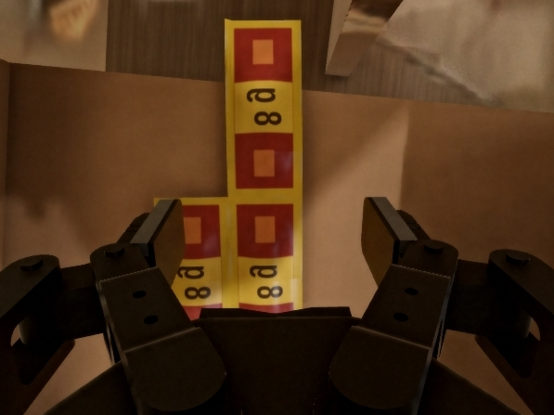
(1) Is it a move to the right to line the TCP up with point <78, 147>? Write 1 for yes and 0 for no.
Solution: 0
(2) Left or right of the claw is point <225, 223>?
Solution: Left
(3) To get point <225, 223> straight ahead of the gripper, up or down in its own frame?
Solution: Down
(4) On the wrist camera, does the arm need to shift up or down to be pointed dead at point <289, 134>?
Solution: Up
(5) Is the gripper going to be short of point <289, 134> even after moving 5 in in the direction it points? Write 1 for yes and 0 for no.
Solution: 0
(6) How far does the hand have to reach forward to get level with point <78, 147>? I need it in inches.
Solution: 3.5 in
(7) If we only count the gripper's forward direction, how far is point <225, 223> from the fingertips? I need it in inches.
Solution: 2.8 in
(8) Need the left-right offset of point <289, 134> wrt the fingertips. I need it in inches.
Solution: 0.4 in to the right
